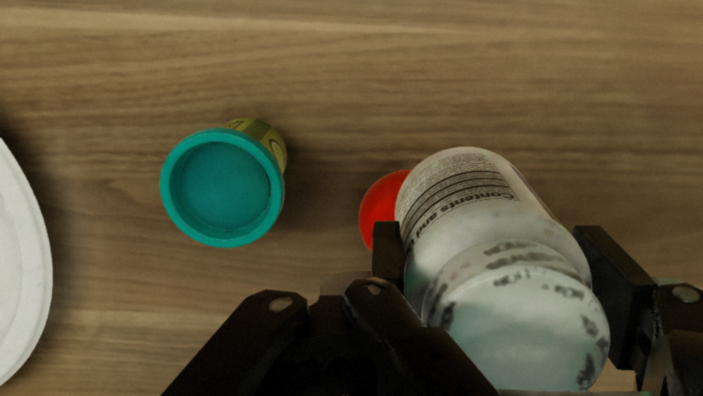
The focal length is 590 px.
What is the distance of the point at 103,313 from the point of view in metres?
0.33

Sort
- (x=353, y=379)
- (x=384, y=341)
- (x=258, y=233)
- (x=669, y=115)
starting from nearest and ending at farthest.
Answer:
1. (x=384, y=341)
2. (x=353, y=379)
3. (x=258, y=233)
4. (x=669, y=115)

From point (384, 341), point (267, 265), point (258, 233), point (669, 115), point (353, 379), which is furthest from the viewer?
point (267, 265)

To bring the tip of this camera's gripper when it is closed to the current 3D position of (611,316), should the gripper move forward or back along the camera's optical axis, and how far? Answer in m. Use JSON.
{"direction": "back", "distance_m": 0.032}

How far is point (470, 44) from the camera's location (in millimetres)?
268

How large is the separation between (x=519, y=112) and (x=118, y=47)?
192 mm

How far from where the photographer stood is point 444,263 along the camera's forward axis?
5.40 inches

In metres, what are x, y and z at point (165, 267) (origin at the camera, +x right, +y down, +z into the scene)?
(-0.100, 0.037, 0.316)

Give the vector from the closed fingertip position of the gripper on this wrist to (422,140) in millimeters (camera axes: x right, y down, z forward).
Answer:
(-3, -42, 116)

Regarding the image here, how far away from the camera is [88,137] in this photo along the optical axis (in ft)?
0.96

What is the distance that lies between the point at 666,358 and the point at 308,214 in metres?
0.22

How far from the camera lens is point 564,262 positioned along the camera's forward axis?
0.418 feet

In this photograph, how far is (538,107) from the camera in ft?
0.91

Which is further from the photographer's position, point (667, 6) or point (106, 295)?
point (106, 295)

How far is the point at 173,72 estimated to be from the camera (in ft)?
0.92

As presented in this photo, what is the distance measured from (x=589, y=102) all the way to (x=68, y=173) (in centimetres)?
25.9

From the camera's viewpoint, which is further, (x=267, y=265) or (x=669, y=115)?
(x=267, y=265)

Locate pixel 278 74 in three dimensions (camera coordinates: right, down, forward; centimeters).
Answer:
(-3.4, -5.8, 27.7)

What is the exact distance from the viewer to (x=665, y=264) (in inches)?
11.81

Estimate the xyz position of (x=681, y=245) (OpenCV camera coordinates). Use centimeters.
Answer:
(16.7, 2.4, 29.6)

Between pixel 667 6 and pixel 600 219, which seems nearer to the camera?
pixel 667 6

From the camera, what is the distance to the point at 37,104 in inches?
11.34

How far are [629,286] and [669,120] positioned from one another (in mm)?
180

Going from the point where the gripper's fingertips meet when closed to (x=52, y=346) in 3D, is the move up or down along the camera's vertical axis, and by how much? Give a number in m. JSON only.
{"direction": "down", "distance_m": 0.071}

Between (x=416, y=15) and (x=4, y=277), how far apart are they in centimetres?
25.9

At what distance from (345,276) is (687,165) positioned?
0.22m

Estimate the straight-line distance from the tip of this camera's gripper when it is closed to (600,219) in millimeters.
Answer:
153
